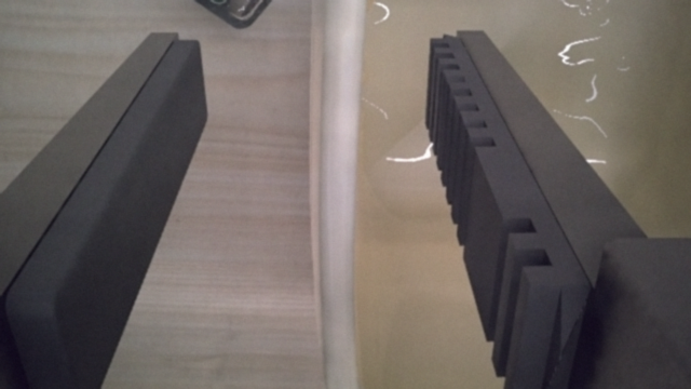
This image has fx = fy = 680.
In camera coordinates, the point at (23, 148) has a depth of 11.6 in.
The picture puts the point at (236, 206) at a depth of 12.3 in.
The actual distance between the point at (153, 304) and the point at (51, 117) is close to 4.0 in.
